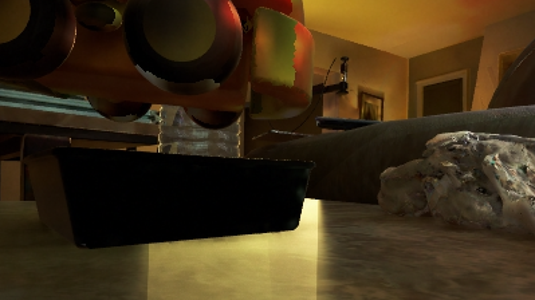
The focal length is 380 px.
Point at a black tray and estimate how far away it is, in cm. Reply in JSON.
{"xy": [71, 206], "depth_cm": 18.8}
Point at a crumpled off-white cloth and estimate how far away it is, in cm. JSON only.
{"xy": [445, 190], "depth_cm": 33.5}
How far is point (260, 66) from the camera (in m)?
0.105
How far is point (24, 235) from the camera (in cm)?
24.0
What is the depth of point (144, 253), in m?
0.190
